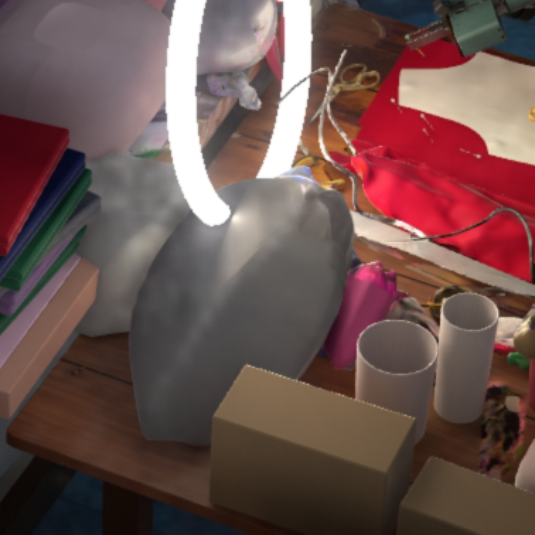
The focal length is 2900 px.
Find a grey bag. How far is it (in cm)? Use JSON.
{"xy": [193, 289], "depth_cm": 422.1}
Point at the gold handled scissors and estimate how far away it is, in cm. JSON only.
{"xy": [354, 82], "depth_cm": 485.8}
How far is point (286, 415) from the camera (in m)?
4.021
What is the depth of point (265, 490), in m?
4.061
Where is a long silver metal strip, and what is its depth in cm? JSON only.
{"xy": [378, 231], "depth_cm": 452.1}
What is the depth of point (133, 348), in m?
4.234
